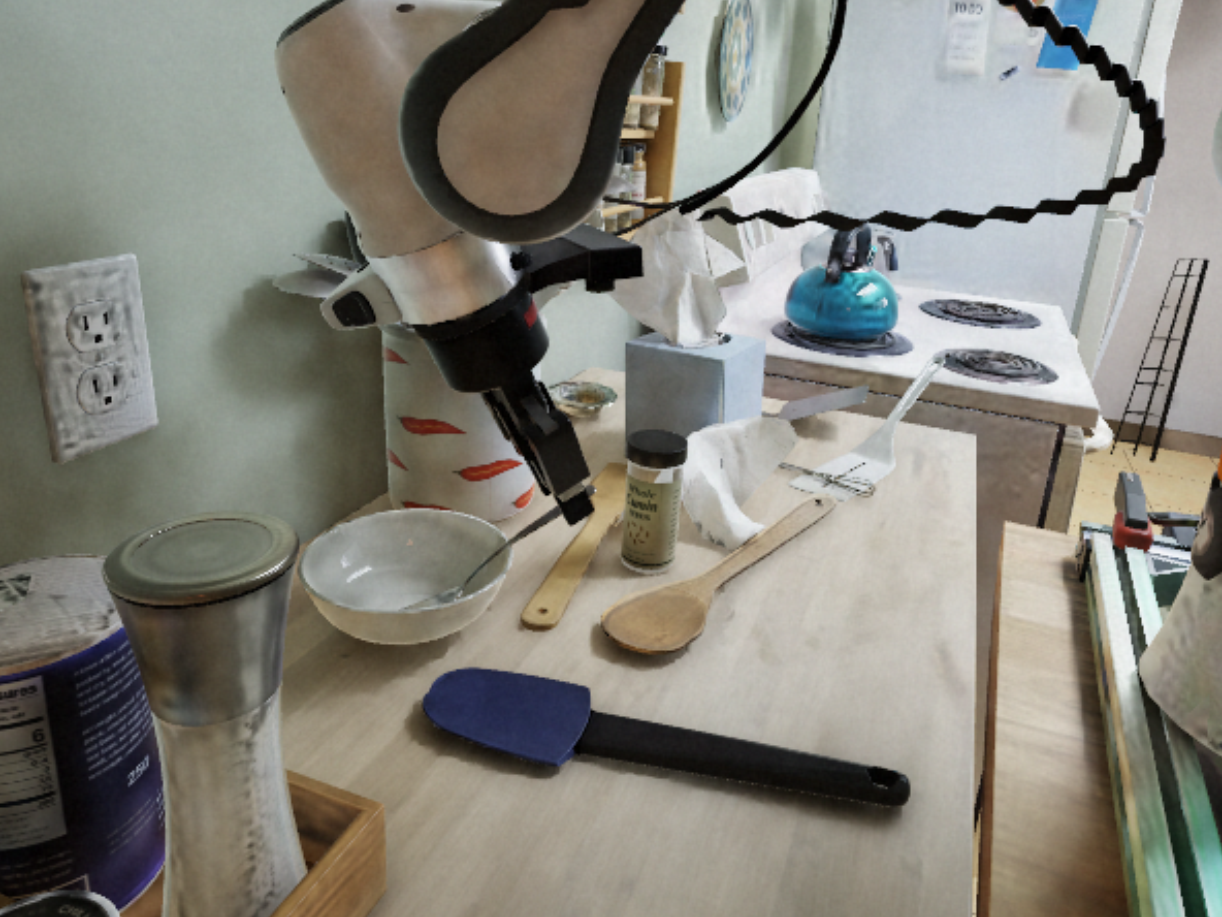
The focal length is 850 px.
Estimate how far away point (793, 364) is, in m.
1.354
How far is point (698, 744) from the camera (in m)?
0.502
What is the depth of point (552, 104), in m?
0.367
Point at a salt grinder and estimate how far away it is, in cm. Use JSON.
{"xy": [205, 682], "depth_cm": 30.9}
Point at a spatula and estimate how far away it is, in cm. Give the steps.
Position in the image: (506, 705)
Endpoints: (423, 697), (910, 794)
Size in the image = √((910 - 423)² + (794 - 697)²) = 497 px
Real size ≈ 29.1 cm
Distance from the camera = focal length · real size / size in the image = 850 · 29.1 / 497 = 49.8 cm
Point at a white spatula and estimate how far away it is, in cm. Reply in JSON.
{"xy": [870, 451], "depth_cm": 97.9}
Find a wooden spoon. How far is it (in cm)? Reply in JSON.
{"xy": [669, 608], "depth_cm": 64.8}
